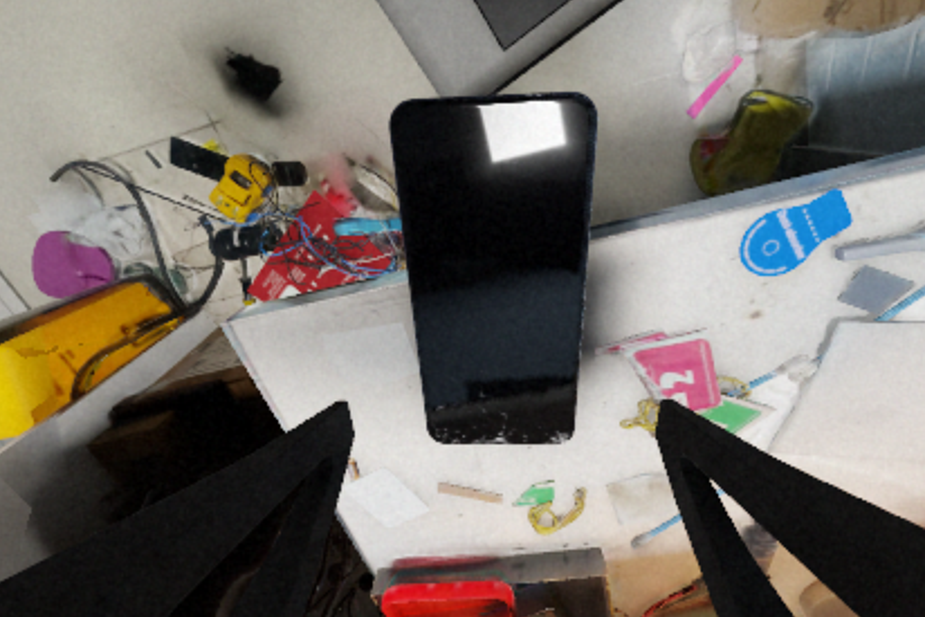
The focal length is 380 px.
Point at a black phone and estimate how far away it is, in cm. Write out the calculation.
Position in the image: (513, 232)
Endpoints: (406, 268), (585, 268)
Size in the image = 585 - 406 = 179 px
Physical size ~ 7.4 cm
Distance = focal length * physical size / size in the image = 380 * 7.4 / 179 = 15.7 cm
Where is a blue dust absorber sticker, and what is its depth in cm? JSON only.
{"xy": [780, 243], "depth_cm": 15.5}
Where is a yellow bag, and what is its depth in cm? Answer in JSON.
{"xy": [742, 144], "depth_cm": 81.7}
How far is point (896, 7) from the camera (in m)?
0.512
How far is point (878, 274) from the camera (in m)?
0.158
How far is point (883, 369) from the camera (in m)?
0.174
